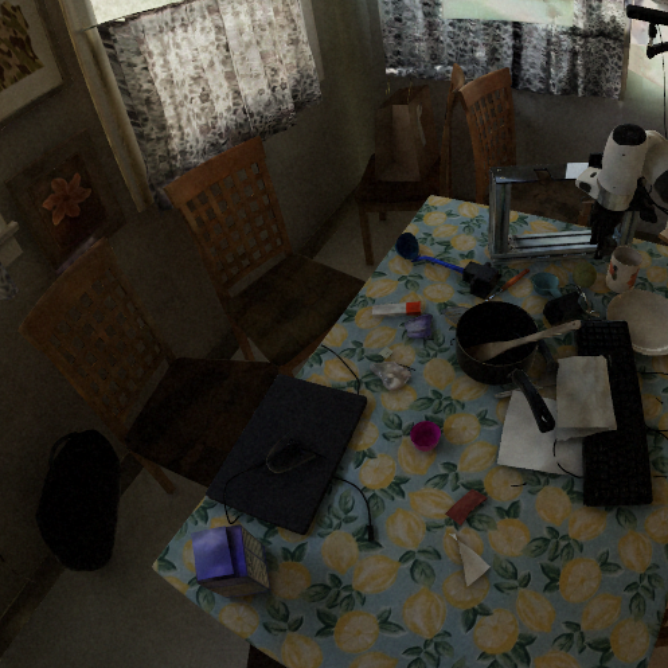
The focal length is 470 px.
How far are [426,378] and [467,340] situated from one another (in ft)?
0.459

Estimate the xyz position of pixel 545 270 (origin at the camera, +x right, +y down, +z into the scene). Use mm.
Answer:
(574, -161, 1174)

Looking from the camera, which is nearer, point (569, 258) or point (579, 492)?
point (579, 492)

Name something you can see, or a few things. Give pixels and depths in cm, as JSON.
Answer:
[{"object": "light blue measuring cup", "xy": [561, 307], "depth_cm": 102.2}, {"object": "chair", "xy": [399, 198], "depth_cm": 210.2}, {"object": "black laptop", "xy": [323, 418], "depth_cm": 98.4}, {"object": "black bag", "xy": [78, 516], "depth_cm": 130.9}]

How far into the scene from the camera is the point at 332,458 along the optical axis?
0.916 m

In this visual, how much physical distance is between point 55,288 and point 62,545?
0.872 m

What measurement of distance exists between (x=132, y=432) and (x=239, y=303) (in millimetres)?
641

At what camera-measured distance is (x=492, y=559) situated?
2.409 ft

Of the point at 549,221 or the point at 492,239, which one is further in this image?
the point at 549,221

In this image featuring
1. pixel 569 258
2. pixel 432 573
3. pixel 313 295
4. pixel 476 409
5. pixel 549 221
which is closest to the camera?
pixel 432 573

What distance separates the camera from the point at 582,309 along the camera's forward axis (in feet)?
3.434

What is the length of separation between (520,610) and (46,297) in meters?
1.365

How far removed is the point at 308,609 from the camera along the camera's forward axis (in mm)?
736

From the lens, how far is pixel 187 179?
151.3 cm

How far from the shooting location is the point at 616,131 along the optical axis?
0.722 m

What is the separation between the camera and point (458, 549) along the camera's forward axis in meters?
0.762

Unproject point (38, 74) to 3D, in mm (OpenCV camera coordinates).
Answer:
(-863, -699, 998)

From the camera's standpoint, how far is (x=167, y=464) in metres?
1.331
